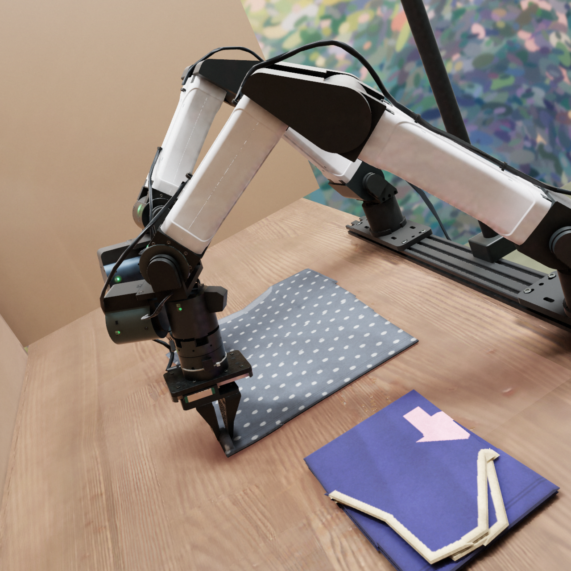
> What distance is the spot at pixel [430, 164] from the camera at? Reply in plain English.
The depth of the spot at pixel [430, 164] is 62.1 centimeters.
> Which is farther out, the shirt @ [379, 467] or the spot at pixel [218, 9]? Reply in plain English.
Comparing the spot at pixel [218, 9] and the shirt @ [379, 467], the more distant object is the spot at pixel [218, 9].
> What depth would a depth sensor at the camera report for the spot at pixel [366, 122]? Reply in plain English.
The spot at pixel [366, 122] sits 58.9 centimeters from the camera.
> Depth estimate for the spot at pixel [291, 222], please. Reply in plain English.
The estimated depth of the spot at pixel [291, 222] from the camera is 152.0 centimeters.
